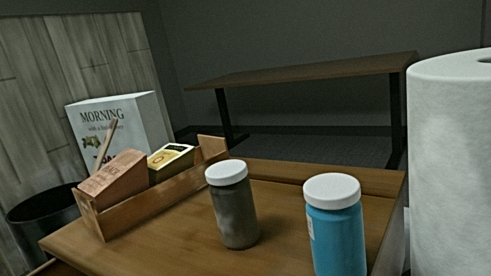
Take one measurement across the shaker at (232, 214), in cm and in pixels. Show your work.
True span ≈ 4.1 cm
Opposite edges: (215, 218), (255, 209)
Span in pixels = √((255 - 215)² + (218 - 209)²) = 41 px
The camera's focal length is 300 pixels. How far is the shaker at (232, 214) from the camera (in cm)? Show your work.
Depth = focal length · true span / span in pixels = 300 · 4.1 / 41 = 30.0 cm
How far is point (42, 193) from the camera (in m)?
0.566
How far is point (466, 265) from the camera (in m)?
0.237
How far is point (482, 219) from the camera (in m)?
0.216
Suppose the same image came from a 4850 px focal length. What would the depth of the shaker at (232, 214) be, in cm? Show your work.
Depth = focal length · true span / span in pixels = 4850 · 4.1 / 41 = 485.0 cm
